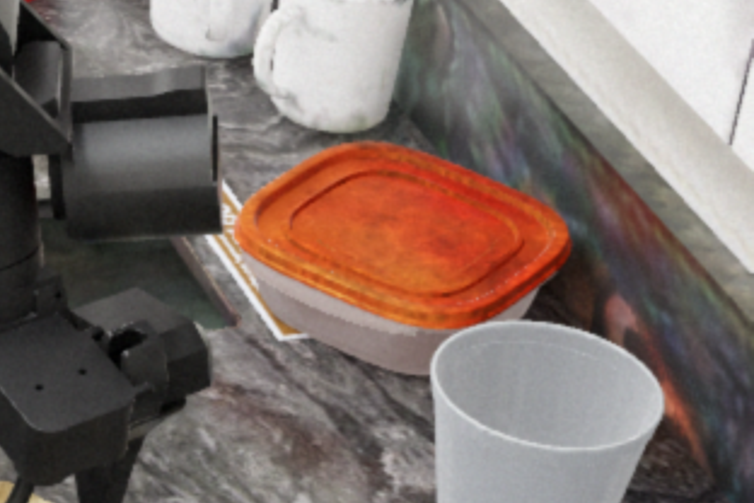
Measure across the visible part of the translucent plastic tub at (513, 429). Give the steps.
Real span ≈ 10.4 cm
Edges: (435, 442), (647, 442)
Span in pixels = 647 - 435 = 212 px
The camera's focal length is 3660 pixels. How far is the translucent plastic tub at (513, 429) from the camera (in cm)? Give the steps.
Distance = focal length × real span / span in pixels = 3660 × 10.4 / 212 = 179.5 cm
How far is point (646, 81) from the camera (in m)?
1.95
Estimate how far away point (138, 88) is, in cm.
142.2
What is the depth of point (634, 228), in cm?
193.7
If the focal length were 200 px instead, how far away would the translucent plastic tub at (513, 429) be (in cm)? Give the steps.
Distance = focal length × real span / span in pixels = 200 × 10.4 / 212 = 9.8 cm
